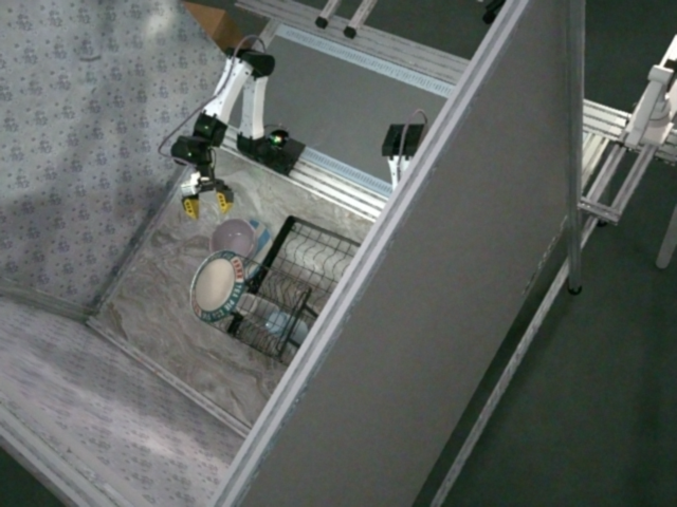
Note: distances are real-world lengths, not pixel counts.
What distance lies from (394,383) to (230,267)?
0.781m

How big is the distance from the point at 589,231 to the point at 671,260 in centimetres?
34.5

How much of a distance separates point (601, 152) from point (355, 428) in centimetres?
118.3

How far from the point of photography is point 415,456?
159.7 centimetres

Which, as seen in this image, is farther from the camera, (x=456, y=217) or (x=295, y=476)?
(x=456, y=217)

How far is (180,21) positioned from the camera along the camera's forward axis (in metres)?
2.088

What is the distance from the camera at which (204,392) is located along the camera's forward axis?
79.94 inches

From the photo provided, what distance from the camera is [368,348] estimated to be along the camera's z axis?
3.257 ft

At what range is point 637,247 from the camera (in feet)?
8.261

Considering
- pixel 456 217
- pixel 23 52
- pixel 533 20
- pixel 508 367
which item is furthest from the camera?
pixel 508 367

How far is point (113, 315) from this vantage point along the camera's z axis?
2.224 meters

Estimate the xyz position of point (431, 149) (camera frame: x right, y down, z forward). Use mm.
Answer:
(128, -144, 933)

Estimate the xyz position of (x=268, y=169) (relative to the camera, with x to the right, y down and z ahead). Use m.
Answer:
(-0.230, -0.275, 2.213)

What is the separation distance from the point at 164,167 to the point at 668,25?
6.838 feet

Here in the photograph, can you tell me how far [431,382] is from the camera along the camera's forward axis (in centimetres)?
141.1

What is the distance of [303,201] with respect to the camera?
2130 millimetres
